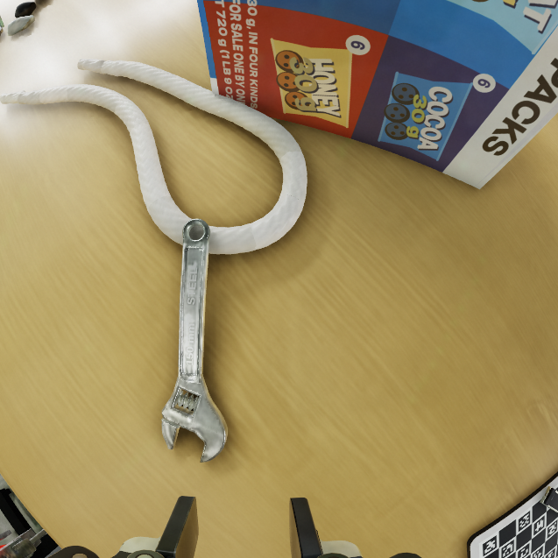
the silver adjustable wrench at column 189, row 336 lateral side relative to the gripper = left
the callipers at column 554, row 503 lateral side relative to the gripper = right
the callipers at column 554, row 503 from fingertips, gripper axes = 27 cm to the right, 10 cm down and 5 cm forward
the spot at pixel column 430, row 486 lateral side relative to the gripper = right
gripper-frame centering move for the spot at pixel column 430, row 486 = 13 cm to the right and 4 cm down
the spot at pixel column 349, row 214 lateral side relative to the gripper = right
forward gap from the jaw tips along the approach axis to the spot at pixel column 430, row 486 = 7 cm
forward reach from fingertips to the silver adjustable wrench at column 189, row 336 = 7 cm
